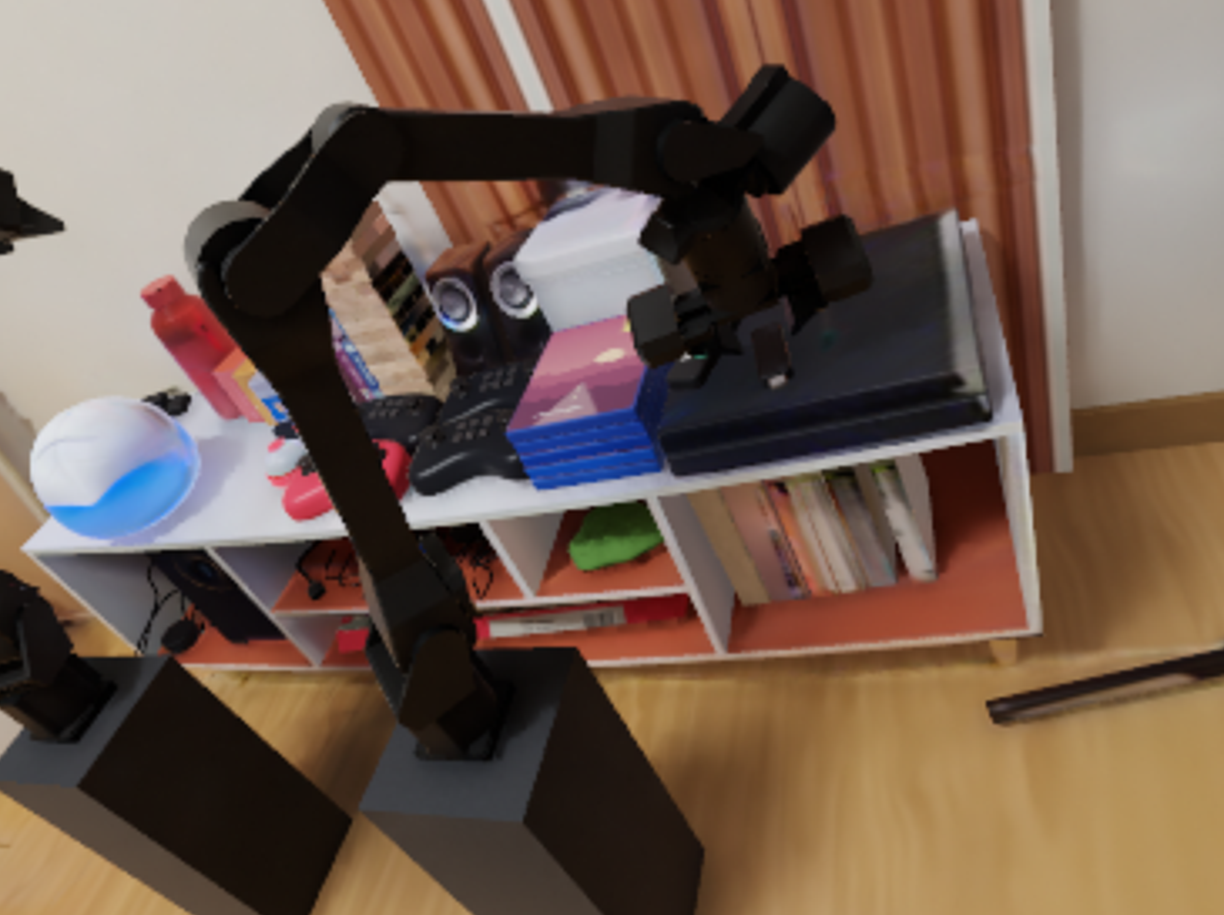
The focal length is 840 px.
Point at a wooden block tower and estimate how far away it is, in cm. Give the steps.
Location: (377, 326)
Edge pixels: (366, 361), (438, 325)
Size in pixels = sqrt((438 - 366)^2 + (361 - 325)^2) = 80 px
True size ≈ 9.7 cm
Distance from the camera = focal length * true size / size in pixels = 840 * 9.7 / 80 = 101.8 cm
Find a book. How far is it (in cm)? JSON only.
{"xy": [739, 497], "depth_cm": 82.9}
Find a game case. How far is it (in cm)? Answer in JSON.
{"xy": [605, 367], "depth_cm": 80.3}
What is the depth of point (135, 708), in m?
0.809
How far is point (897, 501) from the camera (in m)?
0.791
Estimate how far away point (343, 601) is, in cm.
103.4
